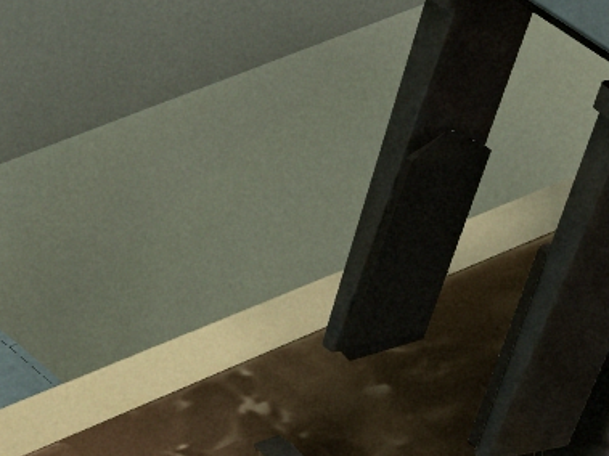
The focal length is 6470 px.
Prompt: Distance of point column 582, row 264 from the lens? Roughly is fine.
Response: 5 feet.

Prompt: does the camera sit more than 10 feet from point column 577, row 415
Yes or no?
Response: No.

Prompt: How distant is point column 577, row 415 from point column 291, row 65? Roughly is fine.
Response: 4 feet.

